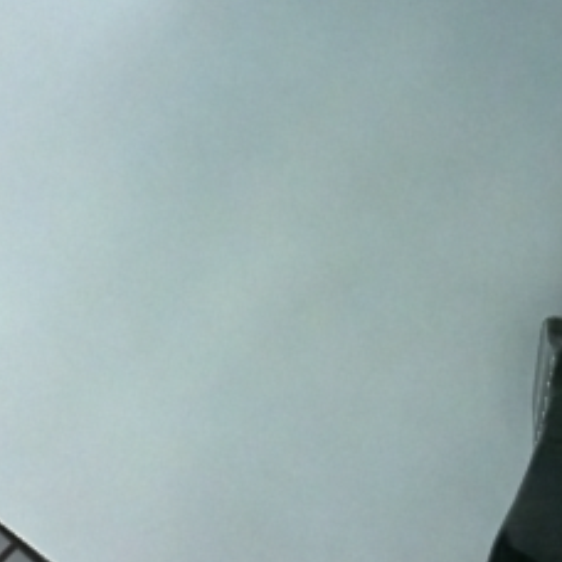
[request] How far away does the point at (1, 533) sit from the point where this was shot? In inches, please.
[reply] 7.8
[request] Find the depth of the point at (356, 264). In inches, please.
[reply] 4.9
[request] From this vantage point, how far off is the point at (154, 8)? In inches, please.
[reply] 4.9
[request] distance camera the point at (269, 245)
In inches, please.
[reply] 5.1
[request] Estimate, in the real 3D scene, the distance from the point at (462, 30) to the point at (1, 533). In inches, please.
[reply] 7.3
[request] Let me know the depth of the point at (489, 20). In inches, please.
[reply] 4.3
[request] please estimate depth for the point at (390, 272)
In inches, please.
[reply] 4.9
